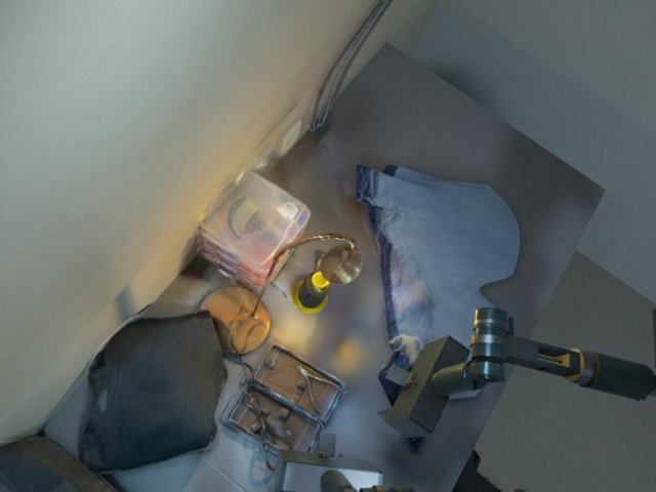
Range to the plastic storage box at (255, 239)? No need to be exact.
Roughly 1.12 m from the viewpoint.
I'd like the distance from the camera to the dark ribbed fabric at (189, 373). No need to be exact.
Roughly 1.06 m from the viewpoint.
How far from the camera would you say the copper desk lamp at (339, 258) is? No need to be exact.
That's 0.99 m.
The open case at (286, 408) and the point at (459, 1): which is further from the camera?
My answer is the point at (459, 1).
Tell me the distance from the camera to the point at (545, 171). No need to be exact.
It's about 1.50 m away.
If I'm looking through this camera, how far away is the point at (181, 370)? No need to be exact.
It's roughly 1.06 m from the lens.
